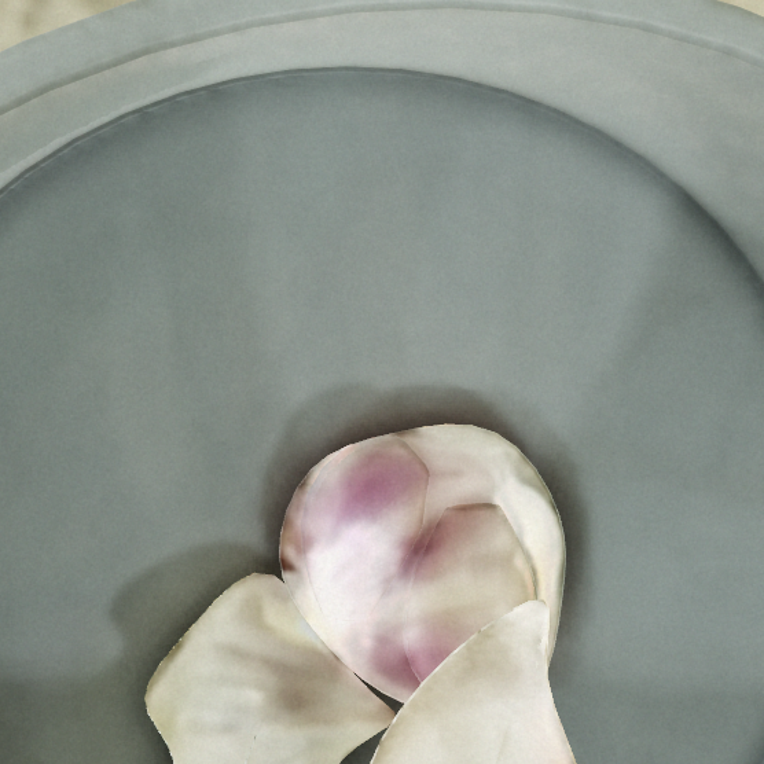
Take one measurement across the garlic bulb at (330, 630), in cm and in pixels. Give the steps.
Real size ≈ 6.7 cm
Opposite edges: (162, 737), (549, 492)
Size in pixels = √((549 − 162)² + (737 − 492)²) = 458 px
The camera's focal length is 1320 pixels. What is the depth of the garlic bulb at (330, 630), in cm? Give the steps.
Distance from the camera = focal length × real size ÷ size in pixels = 1320 × 6.7 ÷ 458 = 19.3 cm
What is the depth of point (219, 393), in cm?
19.2
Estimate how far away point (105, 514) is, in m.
0.19
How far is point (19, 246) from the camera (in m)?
0.18
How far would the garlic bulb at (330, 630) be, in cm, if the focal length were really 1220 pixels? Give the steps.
Distance from the camera = focal length × real size ÷ size in pixels = 1220 × 6.7 ÷ 458 = 17.8 cm
